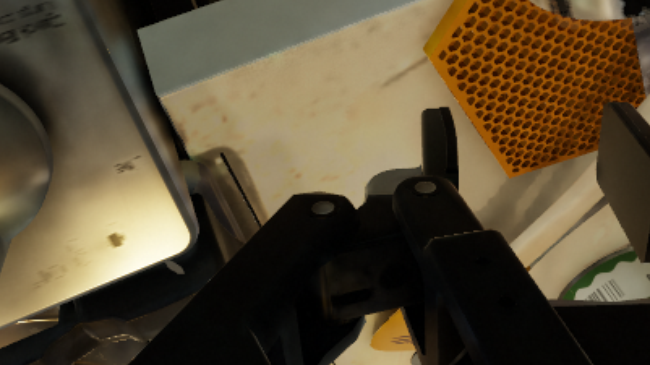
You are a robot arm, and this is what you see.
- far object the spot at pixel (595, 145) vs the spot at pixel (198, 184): The spot at pixel (595, 145).
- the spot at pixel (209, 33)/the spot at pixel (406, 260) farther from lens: The spot at pixel (209, 33).
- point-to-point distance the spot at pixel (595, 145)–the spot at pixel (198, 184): 190 millimeters.
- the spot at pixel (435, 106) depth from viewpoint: 268 millimeters.
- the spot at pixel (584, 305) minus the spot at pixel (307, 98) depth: -145 millimeters.
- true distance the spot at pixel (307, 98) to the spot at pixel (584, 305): 159 millimeters.
